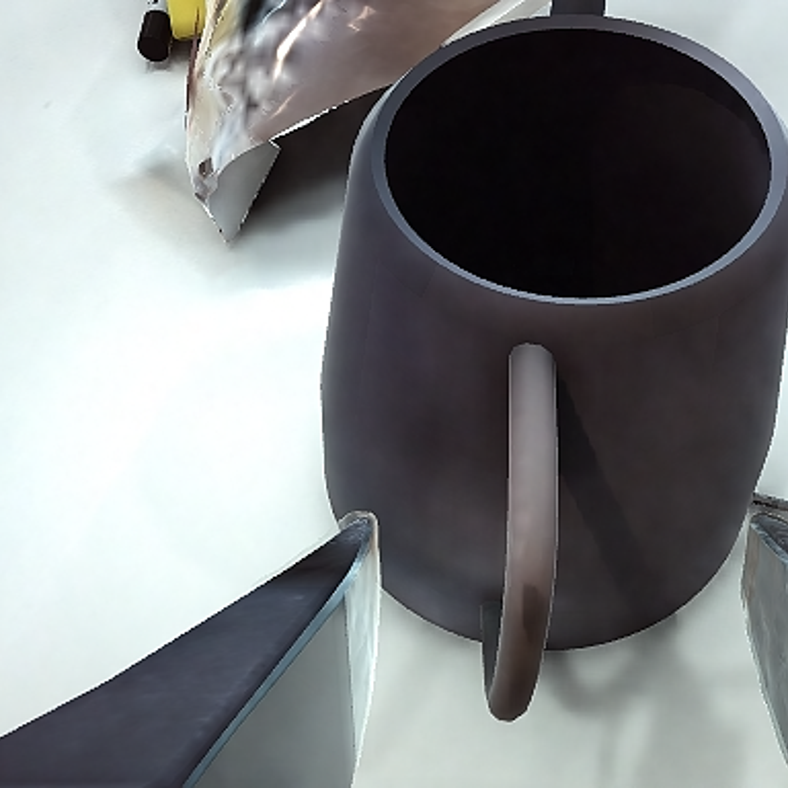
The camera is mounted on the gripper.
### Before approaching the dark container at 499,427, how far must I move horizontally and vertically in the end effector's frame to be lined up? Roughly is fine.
It's 1cm left and 2cm down.

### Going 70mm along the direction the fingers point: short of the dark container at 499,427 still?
Yep

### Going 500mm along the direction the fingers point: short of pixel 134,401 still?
Nope

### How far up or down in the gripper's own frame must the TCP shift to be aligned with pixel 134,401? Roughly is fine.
Move 6cm down.

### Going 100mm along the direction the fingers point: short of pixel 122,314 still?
Yep

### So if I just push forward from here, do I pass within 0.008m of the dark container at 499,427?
Nope

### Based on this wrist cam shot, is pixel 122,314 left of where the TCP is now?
Yep

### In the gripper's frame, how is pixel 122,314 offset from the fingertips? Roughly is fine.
Move 17cm left, 3cm down and 27cm forward.

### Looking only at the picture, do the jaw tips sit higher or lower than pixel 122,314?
The jaw tips are lower in the picture.

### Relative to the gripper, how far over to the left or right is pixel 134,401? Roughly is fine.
From here, 16cm left.

